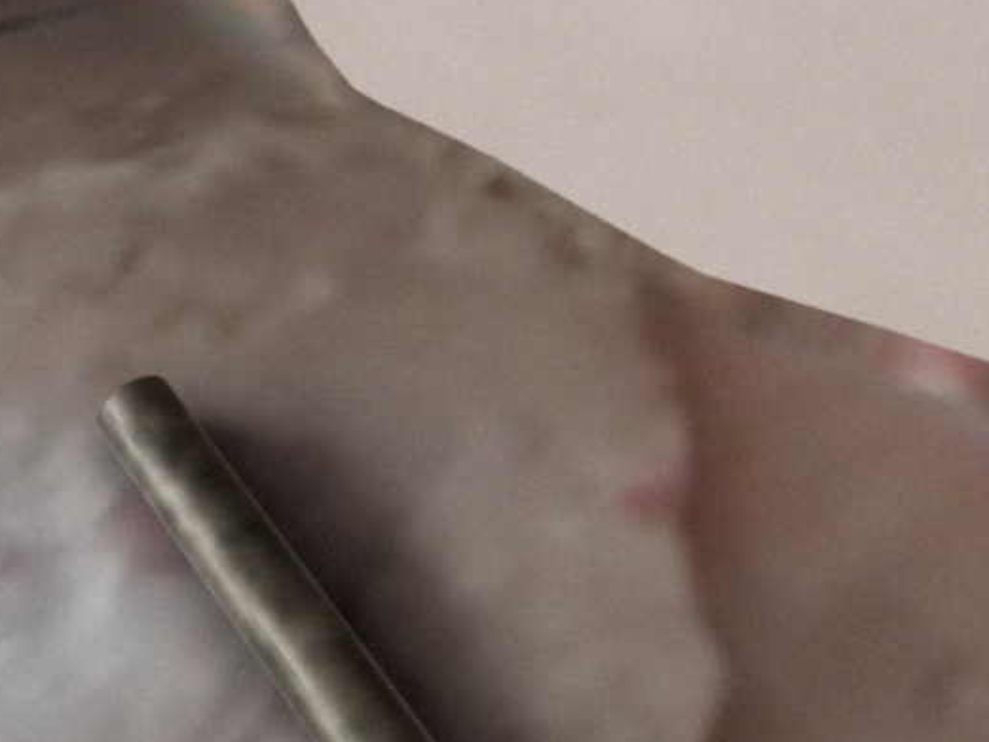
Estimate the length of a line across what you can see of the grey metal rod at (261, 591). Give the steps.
Actual span: about 1.1 cm
Opposite edges: (229, 616), (301, 563)
Span in the image = sqrt((301 - 229)^2 + (616 - 563)^2) = 89 px
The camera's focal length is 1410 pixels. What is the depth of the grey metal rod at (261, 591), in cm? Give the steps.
Distance from the camera = focal length * actual span / span in the image = 1410 * 1.1 / 89 = 17.4 cm
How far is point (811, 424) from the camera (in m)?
0.214
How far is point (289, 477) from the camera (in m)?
0.194
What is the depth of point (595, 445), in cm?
20.5
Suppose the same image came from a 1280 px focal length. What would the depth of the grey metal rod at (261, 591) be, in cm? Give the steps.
Distance from the camera = focal length * actual span / span in the image = 1280 * 1.1 / 89 = 15.8 cm
